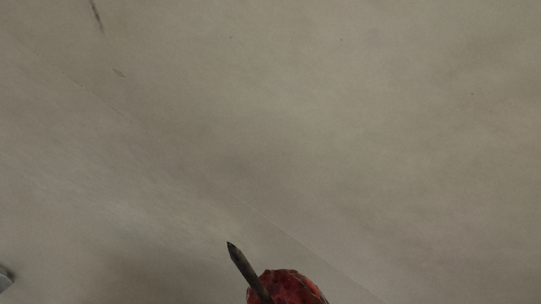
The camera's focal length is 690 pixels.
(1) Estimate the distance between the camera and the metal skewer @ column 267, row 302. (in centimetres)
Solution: Around 17.7 cm.
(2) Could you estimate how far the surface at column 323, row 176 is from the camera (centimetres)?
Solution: Around 36.5 cm.
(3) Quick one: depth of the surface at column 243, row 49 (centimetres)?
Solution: Around 30.4 cm.
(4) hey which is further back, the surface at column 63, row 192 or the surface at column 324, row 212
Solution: The surface at column 63, row 192.
